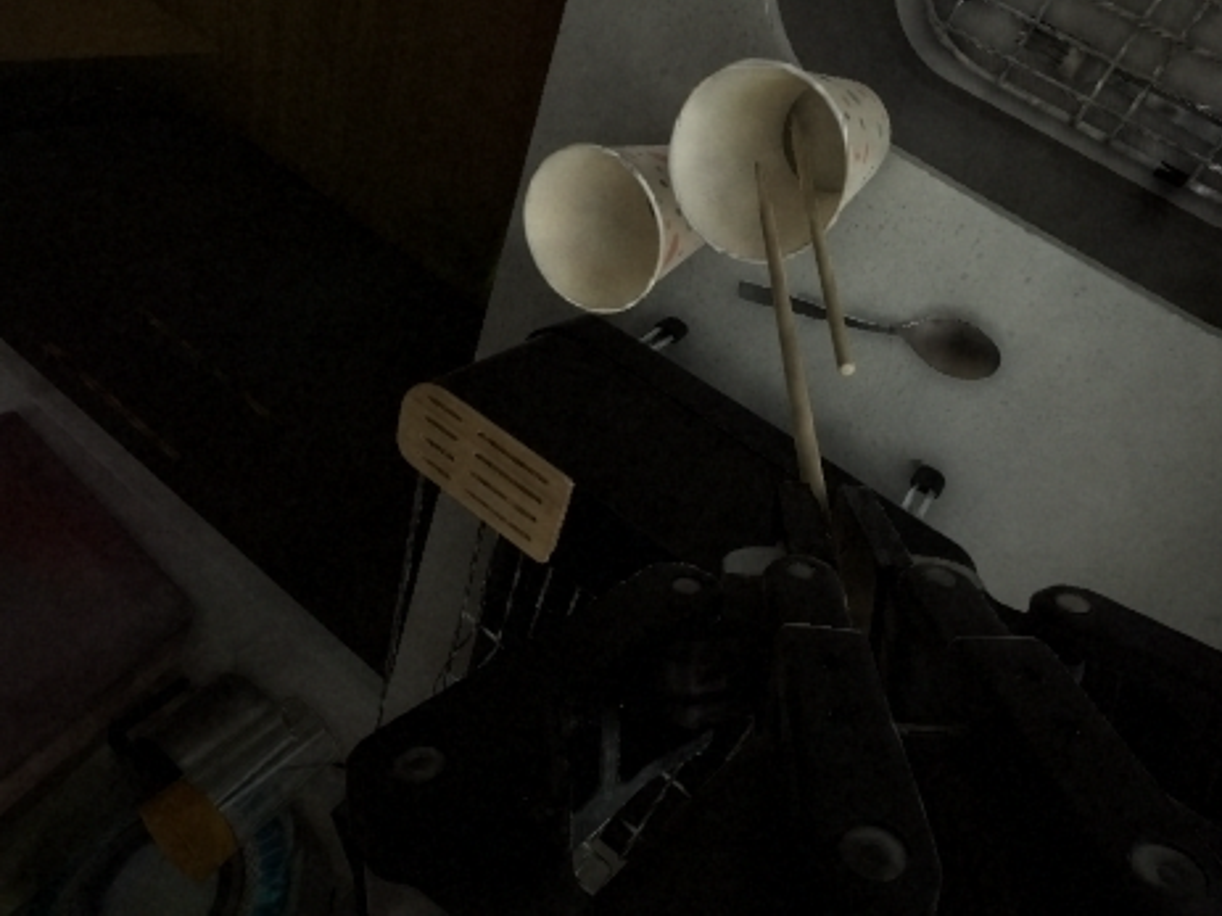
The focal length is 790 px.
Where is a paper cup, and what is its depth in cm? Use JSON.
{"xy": [640, 230], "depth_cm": 49.8}
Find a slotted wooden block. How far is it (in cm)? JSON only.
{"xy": [494, 492], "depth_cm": 40.7}
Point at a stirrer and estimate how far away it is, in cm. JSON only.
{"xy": [803, 418], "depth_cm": 18.9}
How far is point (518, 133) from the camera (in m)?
1.666
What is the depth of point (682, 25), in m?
0.457
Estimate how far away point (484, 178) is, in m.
1.761
